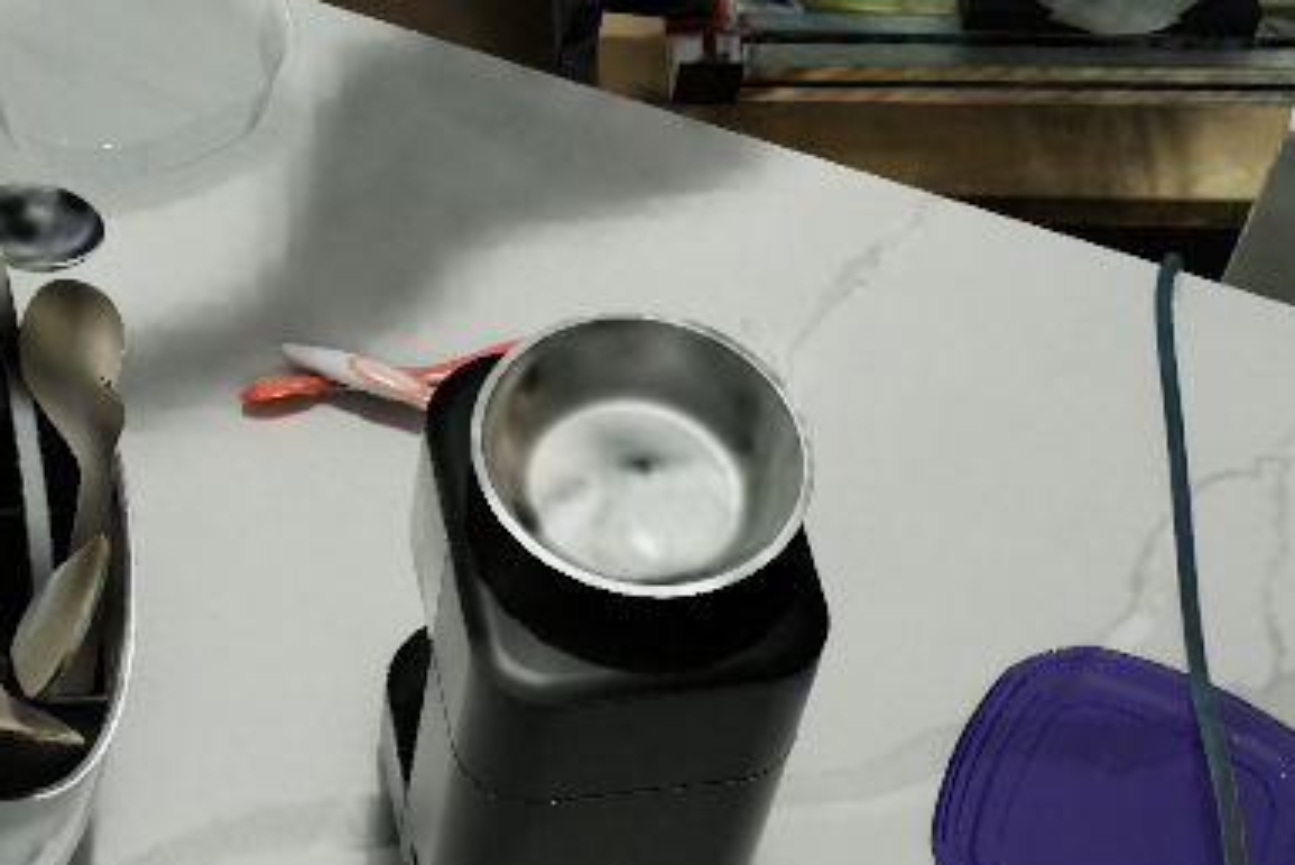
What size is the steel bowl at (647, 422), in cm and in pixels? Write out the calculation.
Physical size ≈ 13.5 cm
Edge pixels: (470, 454), (813, 454)
Size in pixels = 813 - 470 = 343 px
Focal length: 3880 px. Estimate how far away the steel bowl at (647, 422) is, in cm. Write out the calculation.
Distance = focal length · physical size / size in pixels = 3880 · 13.5 / 343 = 152.7 cm
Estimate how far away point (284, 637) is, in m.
1.787
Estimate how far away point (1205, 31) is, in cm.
223.1
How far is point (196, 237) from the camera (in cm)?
192.0
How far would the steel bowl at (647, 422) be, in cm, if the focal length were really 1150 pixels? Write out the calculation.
Distance = focal length · physical size / size in pixels = 1150 · 13.5 / 343 = 45.3 cm
